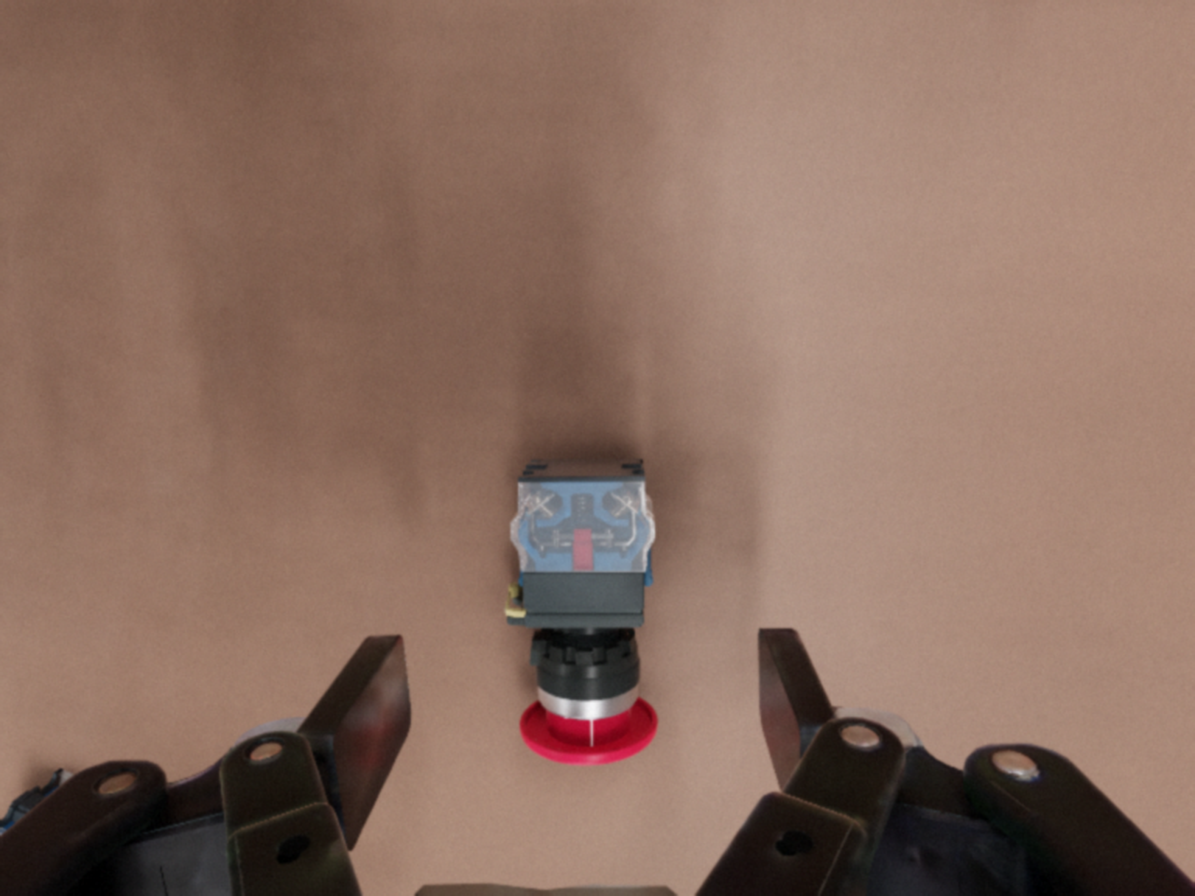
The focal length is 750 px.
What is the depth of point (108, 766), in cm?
10.7
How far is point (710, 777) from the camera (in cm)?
23.9
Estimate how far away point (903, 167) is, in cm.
19.7
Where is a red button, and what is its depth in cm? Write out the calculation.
Pixel: (581, 660)
Edges: (577, 458), (582, 764)
Apparent size = √((582 - 577)² + (764 - 458)²) = 306 px
True size ≈ 7.9 cm
Distance from the camera = focal length · true size / apparent size = 750 · 7.9 / 306 = 19.4 cm
